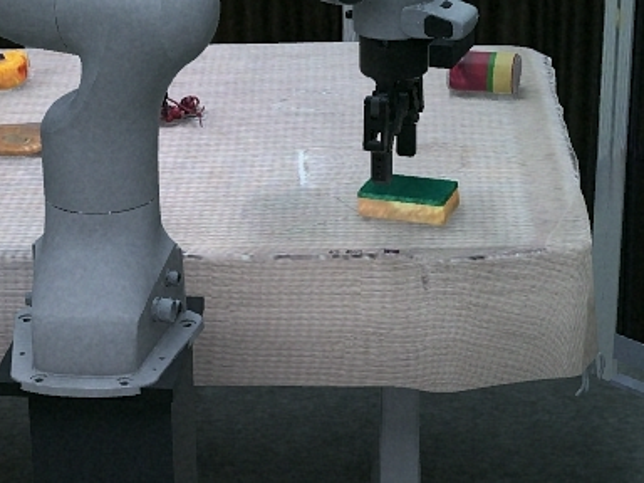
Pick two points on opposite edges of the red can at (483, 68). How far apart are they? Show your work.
Real size ~ 5.4 cm
Opposite edges: (483, 50), (483, 92)
Apparent size = 92 - 50 = 42 px
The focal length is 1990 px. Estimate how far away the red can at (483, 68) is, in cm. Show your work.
Distance from the camera = focal length * real size / apparent size = 1990 * 5.4 / 42 = 255.9 cm
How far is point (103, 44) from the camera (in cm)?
176.5
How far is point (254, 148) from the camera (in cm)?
242.1
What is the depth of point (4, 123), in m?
2.53
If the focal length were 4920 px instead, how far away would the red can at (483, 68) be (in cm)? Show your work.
Distance from the camera = focal length * real size / apparent size = 4920 * 5.4 / 42 = 632.6 cm
